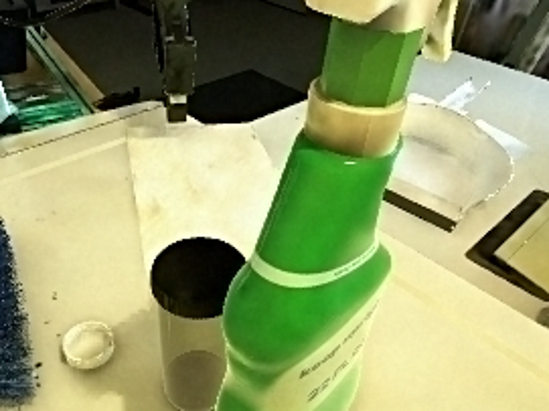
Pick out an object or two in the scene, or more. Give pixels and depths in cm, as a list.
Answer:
- green spray bottle (312, 322): 17.0 cm

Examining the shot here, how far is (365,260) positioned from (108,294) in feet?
0.75

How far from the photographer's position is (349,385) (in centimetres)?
26.1

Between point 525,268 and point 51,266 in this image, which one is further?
point 525,268

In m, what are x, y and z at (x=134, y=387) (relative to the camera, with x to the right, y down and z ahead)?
(-0.093, 0.120, 0.285)

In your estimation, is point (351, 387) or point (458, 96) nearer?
point (351, 387)

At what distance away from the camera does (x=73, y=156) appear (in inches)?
19.43

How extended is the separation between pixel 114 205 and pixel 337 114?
0.34 meters

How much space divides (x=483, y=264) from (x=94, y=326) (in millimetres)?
446

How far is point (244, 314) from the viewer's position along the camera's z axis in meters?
0.17

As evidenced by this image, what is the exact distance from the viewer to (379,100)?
14.8cm

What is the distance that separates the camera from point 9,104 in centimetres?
93.6

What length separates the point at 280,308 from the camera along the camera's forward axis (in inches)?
6.41

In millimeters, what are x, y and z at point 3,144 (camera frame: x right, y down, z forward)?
(-307, -66, 497)

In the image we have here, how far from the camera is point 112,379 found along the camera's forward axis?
287mm

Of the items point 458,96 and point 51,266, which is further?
point 458,96

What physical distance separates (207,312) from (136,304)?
0.15 metres

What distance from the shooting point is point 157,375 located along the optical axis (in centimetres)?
29.5
